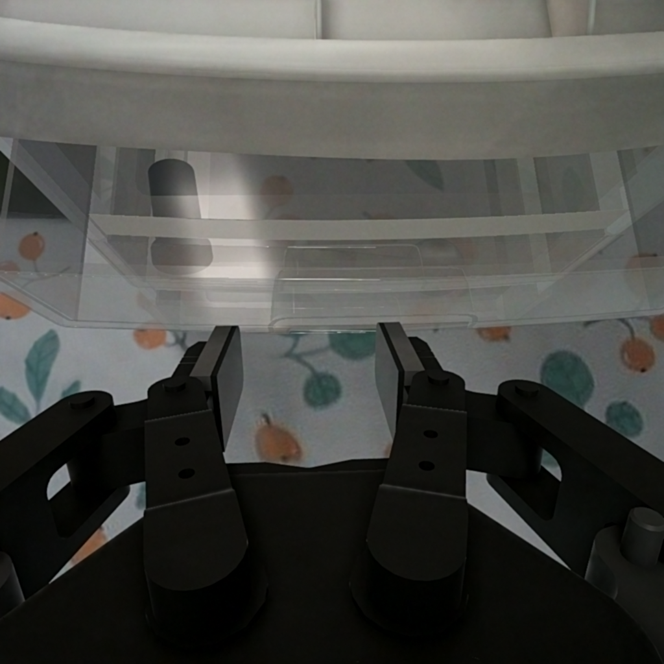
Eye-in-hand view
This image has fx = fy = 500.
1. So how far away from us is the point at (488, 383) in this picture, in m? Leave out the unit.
0.304
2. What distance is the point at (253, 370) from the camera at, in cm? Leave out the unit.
30.1
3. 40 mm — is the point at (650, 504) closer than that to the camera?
no
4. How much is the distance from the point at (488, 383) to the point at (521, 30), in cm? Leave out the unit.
21.3
